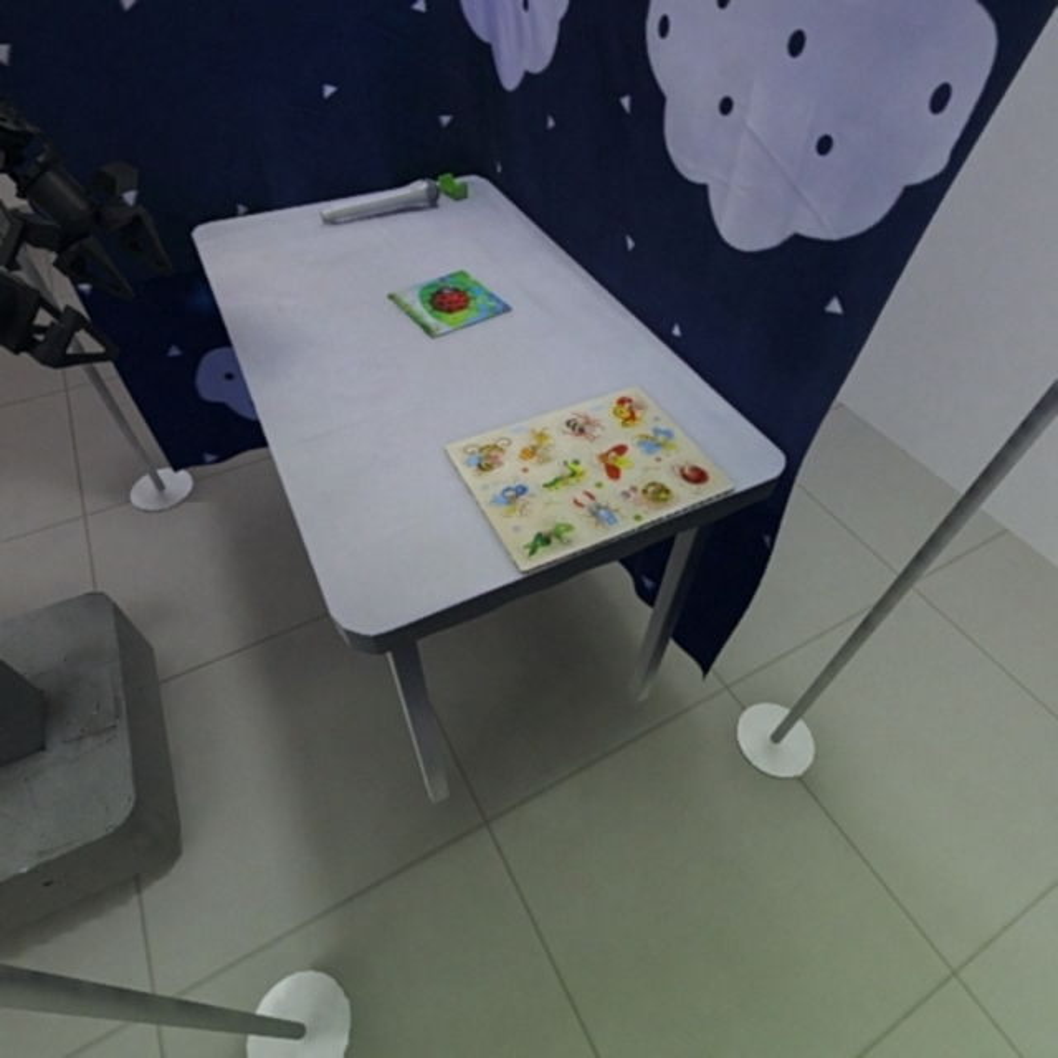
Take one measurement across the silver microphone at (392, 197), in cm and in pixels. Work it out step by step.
Physical span ≈ 23.2 cm
Edges: (321, 210), (439, 190)
Apparent span = √((439 − 321)² + (210 − 190)²) = 120 px
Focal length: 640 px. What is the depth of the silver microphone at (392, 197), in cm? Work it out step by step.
Distance = focal length × physical span ÷ apparent span = 640 × 23.2 ÷ 120 = 123.7 cm
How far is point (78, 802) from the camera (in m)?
1.014
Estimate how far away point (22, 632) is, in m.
1.206
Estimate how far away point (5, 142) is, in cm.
75.8
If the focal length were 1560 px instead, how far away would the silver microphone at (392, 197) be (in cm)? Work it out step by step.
Distance = focal length × physical span ÷ apparent span = 1560 × 23.2 ÷ 120 = 301.6 cm
